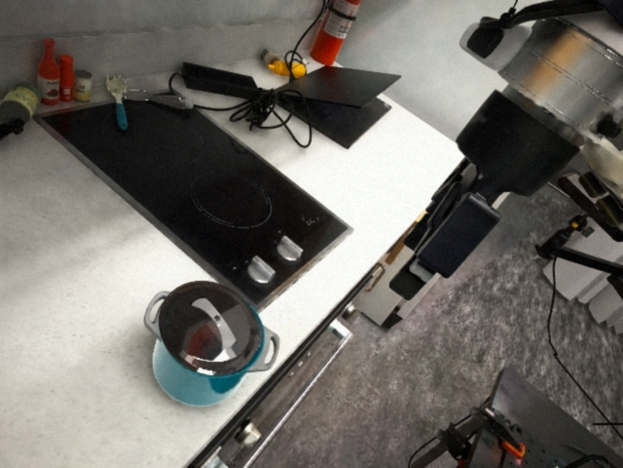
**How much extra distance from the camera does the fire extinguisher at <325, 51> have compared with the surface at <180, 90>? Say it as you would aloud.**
forty-one centimetres

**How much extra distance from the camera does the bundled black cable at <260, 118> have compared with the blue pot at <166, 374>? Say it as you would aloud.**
forty-nine centimetres

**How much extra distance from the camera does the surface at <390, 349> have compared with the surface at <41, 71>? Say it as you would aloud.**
one hundred sixteen centimetres

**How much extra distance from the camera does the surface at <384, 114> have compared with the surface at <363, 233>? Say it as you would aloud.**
forty-one centimetres

